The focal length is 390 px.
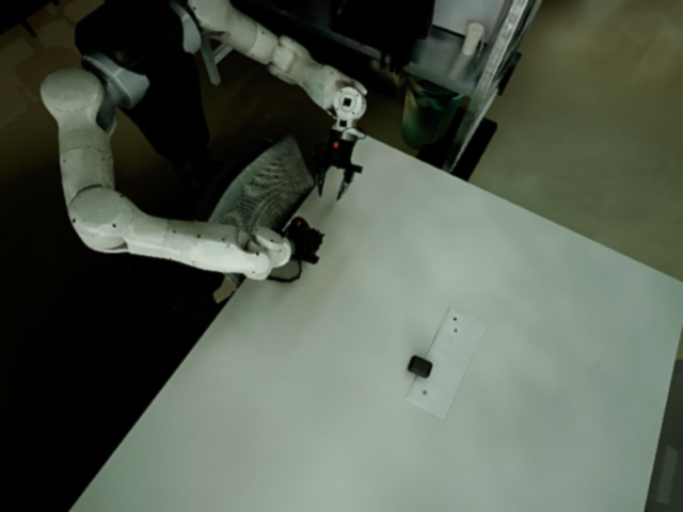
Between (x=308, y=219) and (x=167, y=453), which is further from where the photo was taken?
(x=308, y=219)

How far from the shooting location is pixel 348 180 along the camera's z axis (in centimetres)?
109.4

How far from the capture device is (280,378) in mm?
1058

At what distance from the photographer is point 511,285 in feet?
3.92

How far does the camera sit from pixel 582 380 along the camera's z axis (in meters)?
1.08

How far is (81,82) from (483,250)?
44.65 inches

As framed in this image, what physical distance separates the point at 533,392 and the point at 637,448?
281 mm

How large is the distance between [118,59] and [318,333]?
80.9 cm

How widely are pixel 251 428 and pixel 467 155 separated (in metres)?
1.91

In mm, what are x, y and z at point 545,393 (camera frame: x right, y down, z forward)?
(556, 373, 1061)

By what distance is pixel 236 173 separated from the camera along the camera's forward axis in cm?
111.0

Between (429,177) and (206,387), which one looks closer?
(206,387)

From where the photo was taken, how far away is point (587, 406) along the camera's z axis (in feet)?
3.44

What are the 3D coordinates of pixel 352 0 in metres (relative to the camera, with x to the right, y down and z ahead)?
(0.046, -1.060, 1.619)

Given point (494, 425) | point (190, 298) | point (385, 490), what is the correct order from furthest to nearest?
point (190, 298) > point (494, 425) > point (385, 490)

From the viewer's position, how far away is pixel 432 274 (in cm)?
120.2

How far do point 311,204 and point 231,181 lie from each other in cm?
29.4

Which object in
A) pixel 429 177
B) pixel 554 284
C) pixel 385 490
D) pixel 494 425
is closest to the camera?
pixel 385 490

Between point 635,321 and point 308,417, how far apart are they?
99.2cm

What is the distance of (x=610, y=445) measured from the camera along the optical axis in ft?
3.31

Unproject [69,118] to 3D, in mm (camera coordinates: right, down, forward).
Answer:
(-547, -276, 787)

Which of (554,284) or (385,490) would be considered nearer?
(385,490)

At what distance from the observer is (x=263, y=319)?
1.13m
